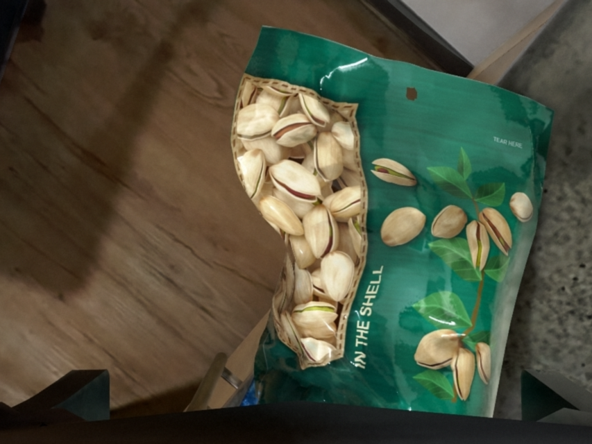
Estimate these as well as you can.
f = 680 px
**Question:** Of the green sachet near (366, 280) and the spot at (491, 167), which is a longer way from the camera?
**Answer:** The spot at (491, 167)

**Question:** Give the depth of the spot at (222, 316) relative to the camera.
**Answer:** 116.2cm

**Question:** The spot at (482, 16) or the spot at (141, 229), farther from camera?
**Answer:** The spot at (141, 229)

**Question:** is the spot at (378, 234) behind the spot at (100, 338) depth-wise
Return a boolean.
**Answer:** False

